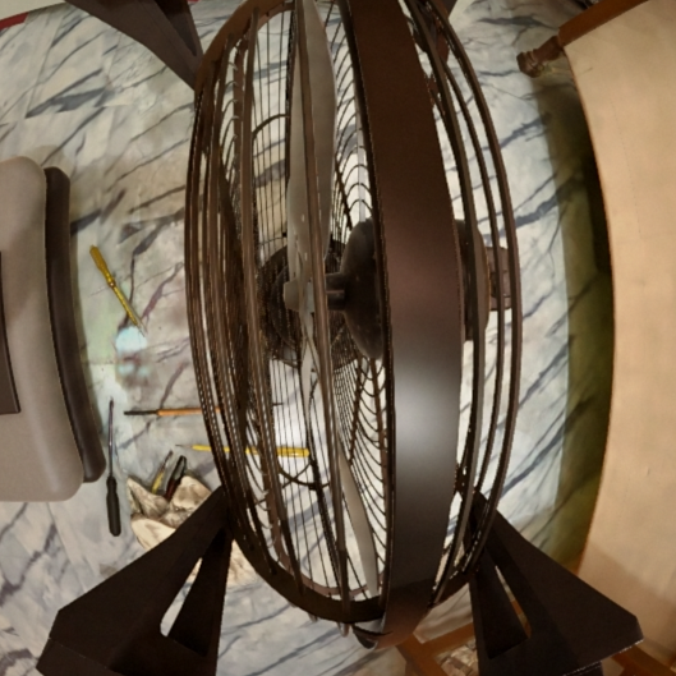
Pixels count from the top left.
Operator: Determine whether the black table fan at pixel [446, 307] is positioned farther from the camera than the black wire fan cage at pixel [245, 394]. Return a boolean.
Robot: false
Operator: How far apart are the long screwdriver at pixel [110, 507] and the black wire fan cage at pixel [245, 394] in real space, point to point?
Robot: 56.2 centimetres
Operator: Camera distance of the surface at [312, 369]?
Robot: 60.0 centimetres
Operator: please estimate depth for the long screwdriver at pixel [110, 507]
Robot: 49.7 centimetres
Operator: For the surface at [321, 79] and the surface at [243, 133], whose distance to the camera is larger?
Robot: the surface at [321, 79]
